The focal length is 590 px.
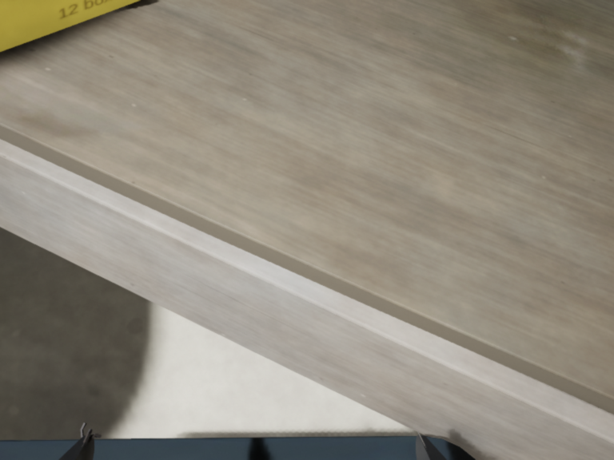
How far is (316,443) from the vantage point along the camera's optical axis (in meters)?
0.294

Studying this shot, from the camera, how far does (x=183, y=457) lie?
0.914 ft

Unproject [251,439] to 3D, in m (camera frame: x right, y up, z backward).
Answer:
(-0.028, -0.104, -0.290)

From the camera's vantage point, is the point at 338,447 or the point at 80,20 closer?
the point at 338,447

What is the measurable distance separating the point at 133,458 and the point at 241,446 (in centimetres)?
5.2

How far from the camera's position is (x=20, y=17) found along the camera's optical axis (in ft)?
1.068

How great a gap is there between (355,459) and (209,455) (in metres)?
0.072

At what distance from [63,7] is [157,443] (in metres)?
0.255

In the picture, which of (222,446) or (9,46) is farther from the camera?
(9,46)

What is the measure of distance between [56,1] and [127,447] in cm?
25.3

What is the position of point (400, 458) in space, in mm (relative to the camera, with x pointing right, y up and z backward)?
(46, -114, -296)

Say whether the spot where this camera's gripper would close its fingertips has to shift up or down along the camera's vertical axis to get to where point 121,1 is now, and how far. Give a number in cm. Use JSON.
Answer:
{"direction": "up", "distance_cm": 20.3}

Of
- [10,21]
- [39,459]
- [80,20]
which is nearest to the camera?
[39,459]

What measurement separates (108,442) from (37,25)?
23.9cm

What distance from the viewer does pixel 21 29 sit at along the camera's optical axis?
0.332 meters

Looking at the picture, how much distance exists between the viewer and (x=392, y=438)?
0.992ft

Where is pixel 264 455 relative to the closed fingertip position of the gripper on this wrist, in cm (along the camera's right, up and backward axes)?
(-0.6, -5.5, -12.0)

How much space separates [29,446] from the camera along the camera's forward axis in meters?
0.269

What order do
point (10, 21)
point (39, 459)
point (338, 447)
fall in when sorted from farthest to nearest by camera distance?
point (10, 21) > point (338, 447) > point (39, 459)

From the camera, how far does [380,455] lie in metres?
0.296

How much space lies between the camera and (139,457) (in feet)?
0.902

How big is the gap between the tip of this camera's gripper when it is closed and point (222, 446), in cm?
13.2

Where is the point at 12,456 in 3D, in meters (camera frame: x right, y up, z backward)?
(-0.137, -0.105, -0.265)

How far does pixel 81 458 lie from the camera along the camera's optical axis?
145mm

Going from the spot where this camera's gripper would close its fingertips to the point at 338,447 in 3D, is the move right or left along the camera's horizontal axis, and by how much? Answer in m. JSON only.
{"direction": "right", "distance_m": 0.031}

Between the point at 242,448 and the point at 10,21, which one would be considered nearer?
the point at 242,448
